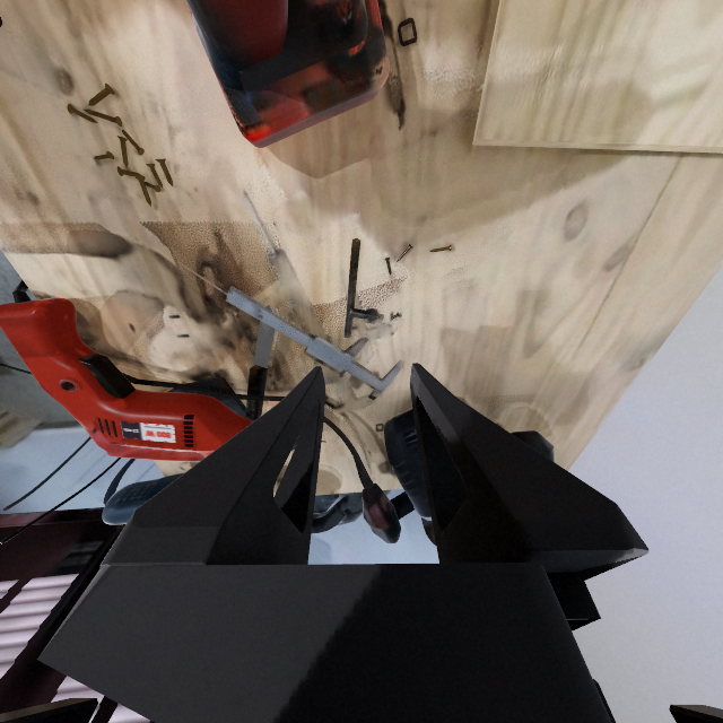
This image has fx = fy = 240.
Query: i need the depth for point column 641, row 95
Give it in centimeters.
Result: Somewhere near 19.2 centimeters.
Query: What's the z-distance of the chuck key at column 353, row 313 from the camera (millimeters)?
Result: Roughly 279 millimeters from the viewpoint.
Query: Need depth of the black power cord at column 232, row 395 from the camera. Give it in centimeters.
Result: 31.5 centimeters from the camera.
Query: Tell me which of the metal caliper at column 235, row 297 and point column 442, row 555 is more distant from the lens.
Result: The metal caliper at column 235, row 297, by depth.
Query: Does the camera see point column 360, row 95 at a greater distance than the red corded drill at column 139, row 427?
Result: No
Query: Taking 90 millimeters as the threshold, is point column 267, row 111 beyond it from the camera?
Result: Yes
